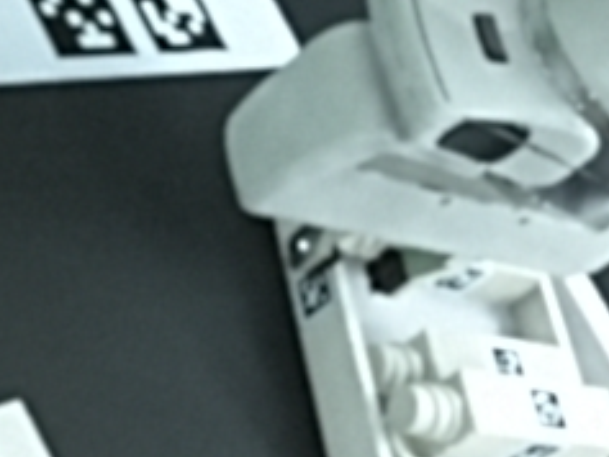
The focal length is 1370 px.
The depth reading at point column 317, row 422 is 0.600 m.
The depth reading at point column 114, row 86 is 0.634 m.
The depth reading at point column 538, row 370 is 0.656 m.
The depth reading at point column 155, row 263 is 0.591 m.
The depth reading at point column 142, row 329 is 0.567 m.
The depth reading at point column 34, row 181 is 0.574 m.
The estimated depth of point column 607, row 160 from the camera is 0.484 m.
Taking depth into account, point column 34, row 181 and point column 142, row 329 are 0.076 m apart.
